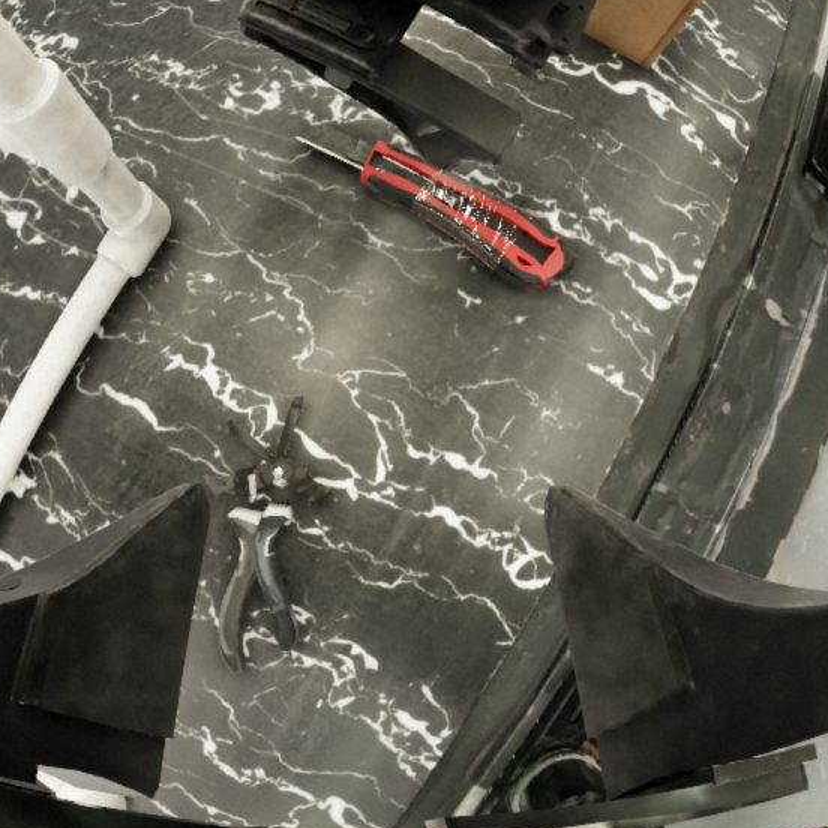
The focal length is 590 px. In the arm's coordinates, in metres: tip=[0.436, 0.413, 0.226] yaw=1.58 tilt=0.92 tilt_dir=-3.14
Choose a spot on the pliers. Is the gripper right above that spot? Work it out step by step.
Pliers: pixel (233, 608)
Going straight down, the gripper lands at: (374, 458)
Error right in the picture ≈ -0.087 m
Error up in the picture ≈ -0.090 m
Picture right, in the arm's axes = (cos(yaw), sin(yaw)) = (cos(1.58), sin(1.58)) = (-0.009, 1.000)
Picture up, in the arm's axes = (-sin(yaw), cos(yaw)) = (-1.000, -0.009)
Move = error right * picture right + error up * picture up = -0.087 * (-0.009, 1.000) + (-0.090) * (-1.000, -0.009) = (0.091, -0.086) m
New position = tip + move = (0.436, 0.413) + (0.091, -0.086) = (0.527, 0.327) m
Length of the move = sqrt(0.091^2 + (-0.086)^2) = 0.125 m
Lined up (within 0.02 m)? 0.125 >= 0.02, so no
